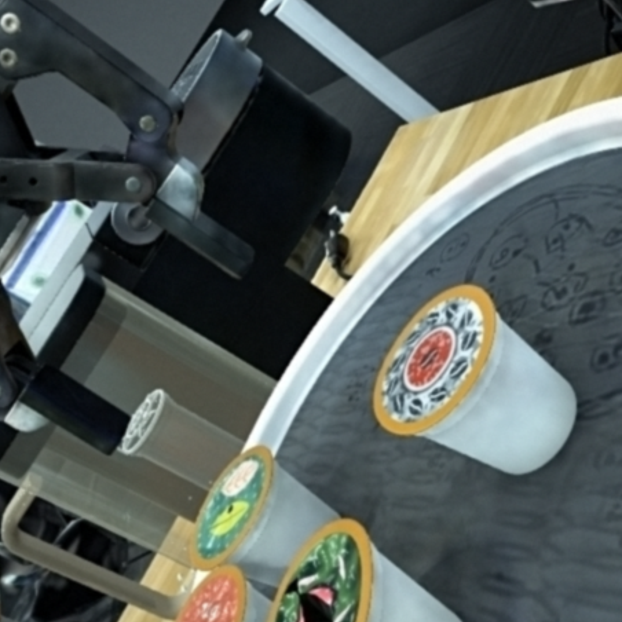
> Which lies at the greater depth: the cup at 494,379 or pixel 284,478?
Pixel 284,478.
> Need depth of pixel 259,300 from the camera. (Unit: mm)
534 mm.
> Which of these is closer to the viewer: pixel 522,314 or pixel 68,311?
Pixel 522,314.
